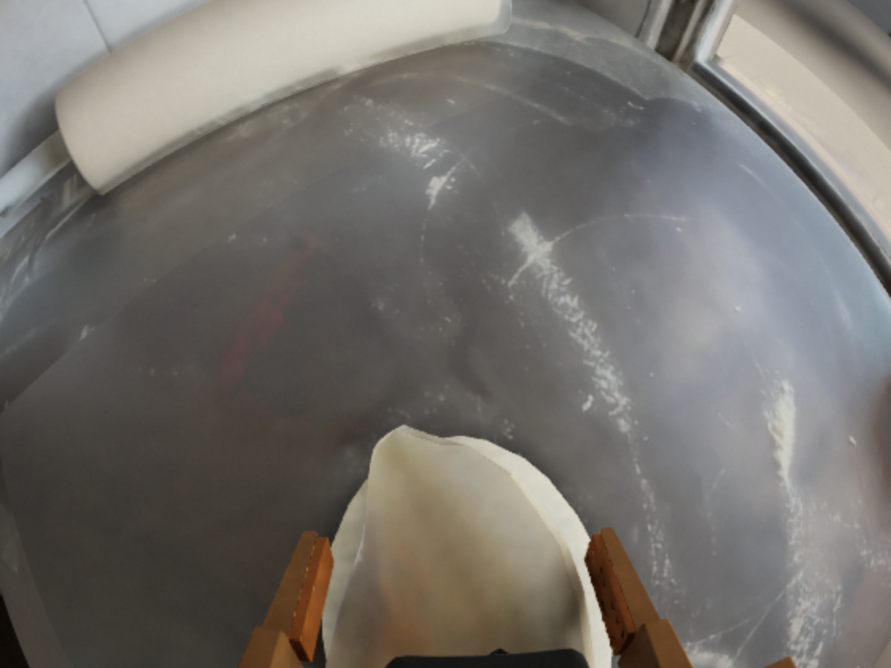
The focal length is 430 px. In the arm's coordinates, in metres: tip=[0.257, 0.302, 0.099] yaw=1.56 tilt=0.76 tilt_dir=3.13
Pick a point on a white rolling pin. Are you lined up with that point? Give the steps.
White rolling pin: pixel (158, 68)
Where the gripper would land if lowered vertically: (456, 546)
Error right in the picture: about -0.172 m
Error up in the picture: about 0.231 m
Picture right, in the arm's axes = (cos(yaw), sin(yaw)) = (cos(1.56), sin(1.56)) = (0.011, 1.000)
Picture up, in the arm's axes = (-sin(yaw), cos(yaw)) = (-1.000, 0.011)
Move = error right * picture right + error up * picture up = -0.172 * (0.011, 1.000) + 0.231 * (-1.000, 0.011) = (-0.233, -0.169) m
Goal = tip + move = (0.257, 0.302) + (-0.233, -0.169) = (0.024, 0.133) m
Length of the move = sqrt((-0.233)^2 + (-0.169)^2) = 0.288 m
Lined up (within 0.02 m)? 0.288 >= 0.02, so no
